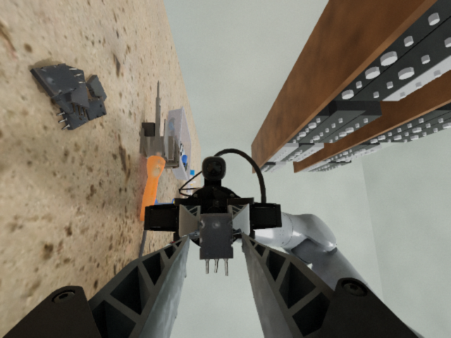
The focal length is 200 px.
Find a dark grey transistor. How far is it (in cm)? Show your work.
Pixel: (211, 245)
Opposite edges: (216, 213), (216, 273)
Span in the image = 273 - 213 = 60 px
Real span: about 3.4 cm
Depth = focal length * real span / span in the image = 200 * 3.4 / 60 = 11.3 cm
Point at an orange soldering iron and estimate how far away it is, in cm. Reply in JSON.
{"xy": [154, 170], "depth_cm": 34.2}
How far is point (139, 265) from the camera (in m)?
0.073
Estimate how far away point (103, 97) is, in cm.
22.3
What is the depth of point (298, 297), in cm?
7.1
